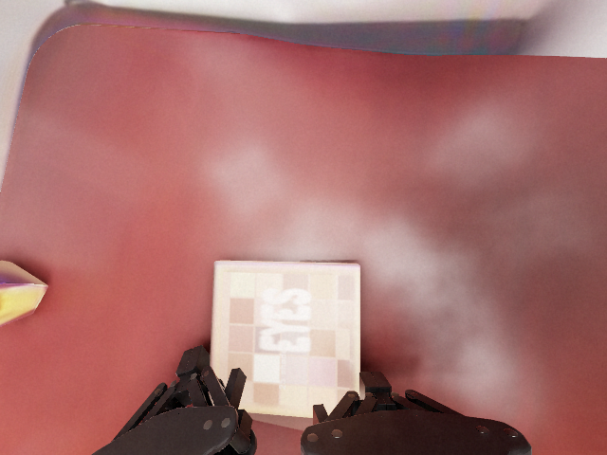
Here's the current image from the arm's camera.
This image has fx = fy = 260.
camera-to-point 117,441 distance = 141 mm
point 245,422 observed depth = 137 mm
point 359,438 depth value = 105 mm
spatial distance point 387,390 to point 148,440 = 129 mm
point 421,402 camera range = 137 mm
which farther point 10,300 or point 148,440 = Point 10,300
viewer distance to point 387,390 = 150 mm
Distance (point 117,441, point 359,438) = 131 mm
